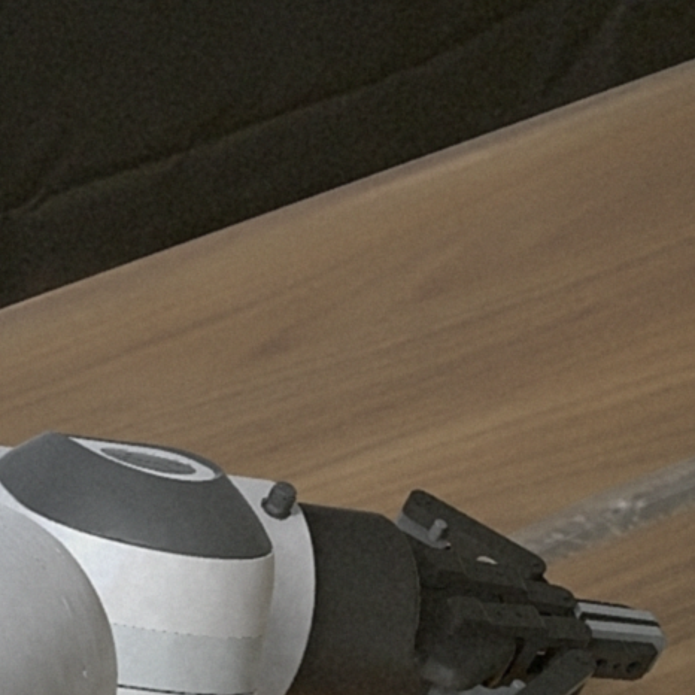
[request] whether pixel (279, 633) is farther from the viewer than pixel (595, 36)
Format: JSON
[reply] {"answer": false}
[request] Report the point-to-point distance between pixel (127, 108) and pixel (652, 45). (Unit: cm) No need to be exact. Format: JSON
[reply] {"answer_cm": 28}
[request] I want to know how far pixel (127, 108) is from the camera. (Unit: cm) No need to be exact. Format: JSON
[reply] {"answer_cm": 176}
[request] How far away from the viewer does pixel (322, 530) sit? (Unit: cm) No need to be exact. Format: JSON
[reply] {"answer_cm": 138}
